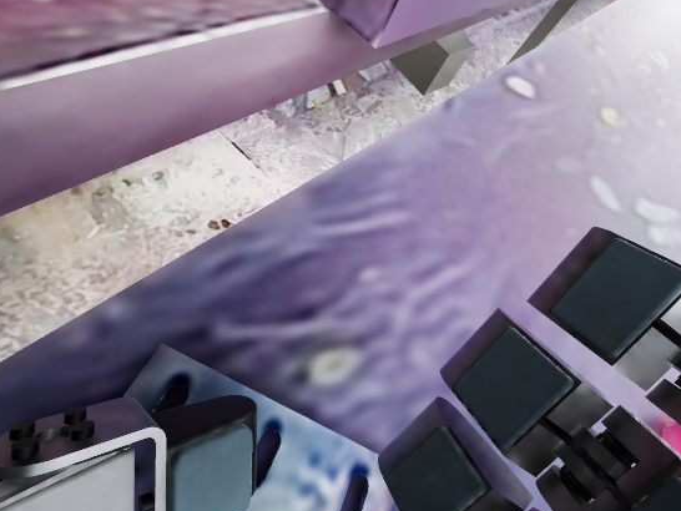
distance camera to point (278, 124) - 1.24 meters
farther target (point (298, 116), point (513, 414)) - Point (298, 116)
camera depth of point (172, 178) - 1.02 meters
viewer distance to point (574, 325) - 0.07 meters
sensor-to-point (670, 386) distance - 0.07 meters
